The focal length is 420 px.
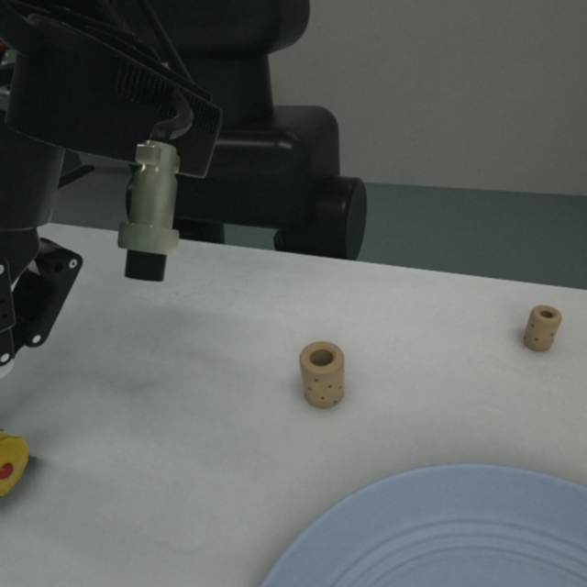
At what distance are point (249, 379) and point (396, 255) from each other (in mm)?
1629

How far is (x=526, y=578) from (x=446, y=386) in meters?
0.10

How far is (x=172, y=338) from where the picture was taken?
30.9 centimetres

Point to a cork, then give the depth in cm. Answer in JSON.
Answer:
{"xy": [323, 363], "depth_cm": 25.0}

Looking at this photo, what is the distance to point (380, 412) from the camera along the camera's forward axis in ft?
0.79

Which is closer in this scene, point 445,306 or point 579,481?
point 579,481

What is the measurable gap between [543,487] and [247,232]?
1.99 metres

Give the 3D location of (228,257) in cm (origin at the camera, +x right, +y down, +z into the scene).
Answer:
(-6.0, -3.4, 39.4)

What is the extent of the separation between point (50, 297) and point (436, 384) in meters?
0.23

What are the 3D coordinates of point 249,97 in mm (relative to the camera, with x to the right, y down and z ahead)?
(-53, -234, 506)

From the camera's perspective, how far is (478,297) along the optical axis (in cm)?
31.6

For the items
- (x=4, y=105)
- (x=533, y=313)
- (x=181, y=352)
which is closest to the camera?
(x=4, y=105)

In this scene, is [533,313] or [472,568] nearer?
[472,568]

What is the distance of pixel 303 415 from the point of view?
244 mm

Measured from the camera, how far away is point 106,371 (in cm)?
28.8

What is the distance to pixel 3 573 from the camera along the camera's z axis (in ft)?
0.62

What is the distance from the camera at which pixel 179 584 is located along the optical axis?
0.18 meters

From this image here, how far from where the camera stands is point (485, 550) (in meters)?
0.18
